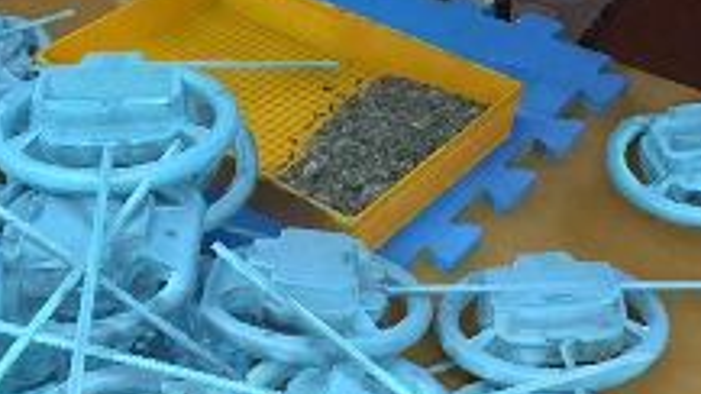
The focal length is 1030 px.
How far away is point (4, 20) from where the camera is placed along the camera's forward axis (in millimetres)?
694

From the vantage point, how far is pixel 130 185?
1.403 ft

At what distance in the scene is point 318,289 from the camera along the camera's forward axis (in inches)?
16.85

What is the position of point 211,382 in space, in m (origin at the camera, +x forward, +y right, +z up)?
(0.380, -0.050, -0.068)

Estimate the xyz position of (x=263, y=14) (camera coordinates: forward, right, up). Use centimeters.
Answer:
(68.8, -5.6, 11.9)

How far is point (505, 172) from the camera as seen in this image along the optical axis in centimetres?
57.0

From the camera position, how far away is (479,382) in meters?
0.454

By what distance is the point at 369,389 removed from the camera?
15.87 inches

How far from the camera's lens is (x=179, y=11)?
68.8cm

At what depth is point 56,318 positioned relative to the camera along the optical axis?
44.4 centimetres

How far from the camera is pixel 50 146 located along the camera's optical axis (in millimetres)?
440

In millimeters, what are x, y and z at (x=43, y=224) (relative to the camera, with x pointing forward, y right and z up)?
(425, -122, -11)
